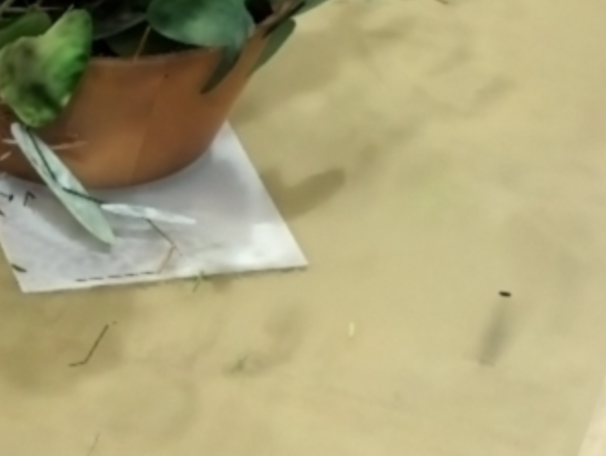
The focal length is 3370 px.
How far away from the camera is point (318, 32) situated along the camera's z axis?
178.0 cm

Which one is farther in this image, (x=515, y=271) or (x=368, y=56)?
(x=368, y=56)

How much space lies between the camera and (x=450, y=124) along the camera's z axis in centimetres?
171.4

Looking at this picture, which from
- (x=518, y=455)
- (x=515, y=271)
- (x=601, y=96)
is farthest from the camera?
(x=601, y=96)

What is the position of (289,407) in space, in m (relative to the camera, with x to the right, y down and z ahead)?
(-0.006, 0.080, 1.505)

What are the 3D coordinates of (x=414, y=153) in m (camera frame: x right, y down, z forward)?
(0.056, -0.037, 1.688)

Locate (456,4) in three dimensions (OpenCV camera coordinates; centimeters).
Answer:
(8.3, -12.0, 181.6)

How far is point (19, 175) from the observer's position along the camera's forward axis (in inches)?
64.27

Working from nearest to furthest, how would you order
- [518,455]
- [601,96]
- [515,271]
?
[518,455], [515,271], [601,96]

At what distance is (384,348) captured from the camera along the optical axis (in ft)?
5.077

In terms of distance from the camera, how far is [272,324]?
1557 millimetres

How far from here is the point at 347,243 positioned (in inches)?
63.65

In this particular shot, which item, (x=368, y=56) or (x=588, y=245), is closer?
(x=588, y=245)

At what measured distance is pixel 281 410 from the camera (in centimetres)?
150.2

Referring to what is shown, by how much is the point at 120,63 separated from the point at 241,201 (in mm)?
121

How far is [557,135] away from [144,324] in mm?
276

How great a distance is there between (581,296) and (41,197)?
26.4 centimetres

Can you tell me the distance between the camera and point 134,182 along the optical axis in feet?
5.363

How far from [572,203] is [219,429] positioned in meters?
0.263

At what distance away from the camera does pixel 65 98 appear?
154.5 cm

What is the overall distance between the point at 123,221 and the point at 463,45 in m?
0.256

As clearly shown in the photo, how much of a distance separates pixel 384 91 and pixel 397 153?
0.195 feet

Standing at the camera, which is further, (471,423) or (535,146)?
(535,146)
